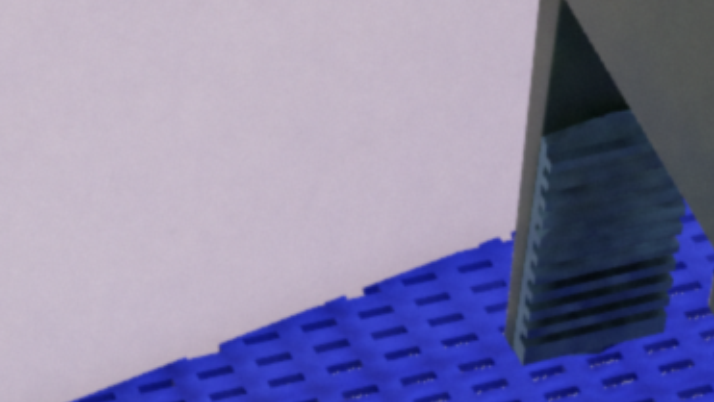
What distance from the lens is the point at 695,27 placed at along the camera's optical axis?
0.51 meters

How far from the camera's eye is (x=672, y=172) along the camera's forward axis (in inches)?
20.66

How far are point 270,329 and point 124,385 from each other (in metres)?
0.03

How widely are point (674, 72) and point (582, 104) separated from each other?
7.8 centimetres

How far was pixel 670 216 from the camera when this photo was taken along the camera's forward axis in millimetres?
614

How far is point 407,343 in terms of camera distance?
790 mm

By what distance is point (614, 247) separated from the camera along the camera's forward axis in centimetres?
61.4

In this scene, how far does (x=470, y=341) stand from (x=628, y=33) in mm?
270

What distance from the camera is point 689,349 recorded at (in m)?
0.79

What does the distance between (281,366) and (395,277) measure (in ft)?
0.12

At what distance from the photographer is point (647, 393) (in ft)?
2.55

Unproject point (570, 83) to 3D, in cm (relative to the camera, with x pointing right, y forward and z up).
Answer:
(3.1, 59.0, 1.7)

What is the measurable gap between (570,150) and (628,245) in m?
0.03

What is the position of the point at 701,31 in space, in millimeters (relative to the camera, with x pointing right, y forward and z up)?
(43, 506, 21)

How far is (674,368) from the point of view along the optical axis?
0.79 meters

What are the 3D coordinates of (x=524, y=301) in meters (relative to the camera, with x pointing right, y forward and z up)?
(0.026, 0.619, -0.015)

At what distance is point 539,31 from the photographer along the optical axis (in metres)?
0.59

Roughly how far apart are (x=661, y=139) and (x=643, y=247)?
0.303 ft
